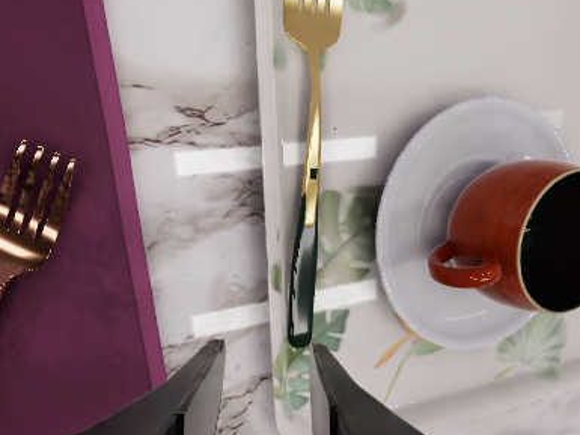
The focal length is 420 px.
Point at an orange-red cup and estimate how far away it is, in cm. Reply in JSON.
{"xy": [534, 246], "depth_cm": 26.4}
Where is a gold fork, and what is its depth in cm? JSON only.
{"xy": [305, 253], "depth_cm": 22.7}
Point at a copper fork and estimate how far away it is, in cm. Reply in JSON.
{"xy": [6, 255], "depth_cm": 18.4}
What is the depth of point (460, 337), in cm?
26.1
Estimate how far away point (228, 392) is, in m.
0.240
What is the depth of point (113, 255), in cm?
20.2
